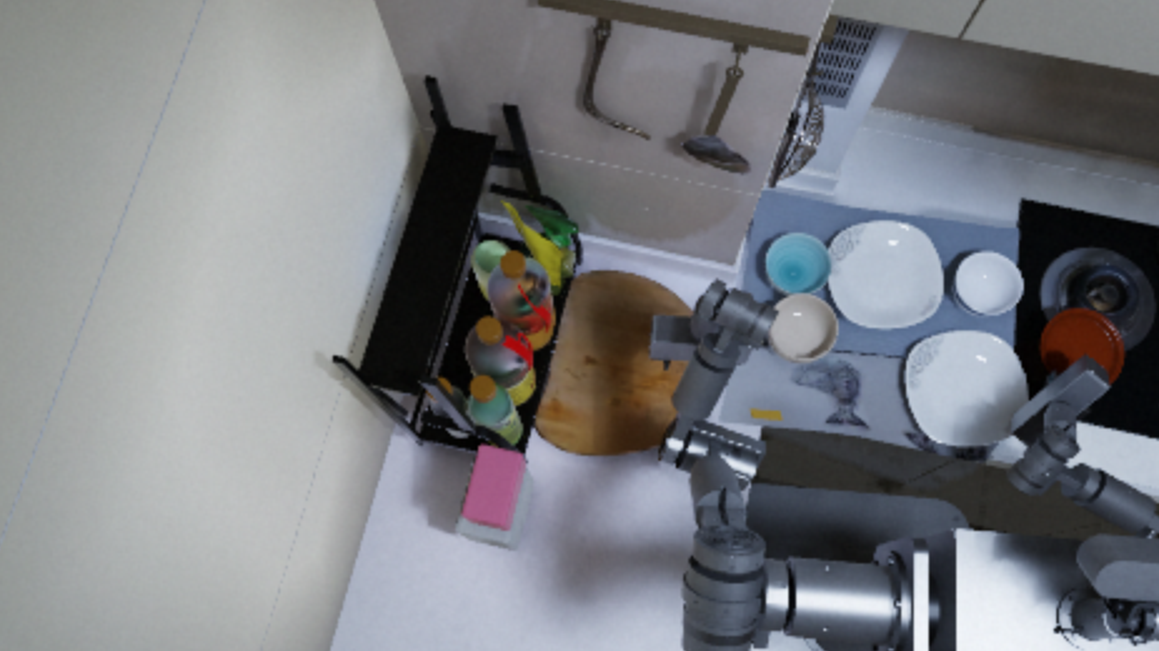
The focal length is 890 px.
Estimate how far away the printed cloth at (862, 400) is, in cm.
167.0
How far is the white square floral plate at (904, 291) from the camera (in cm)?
161.3
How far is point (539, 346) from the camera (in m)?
1.607
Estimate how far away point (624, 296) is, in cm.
165.5
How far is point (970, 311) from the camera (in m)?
1.617
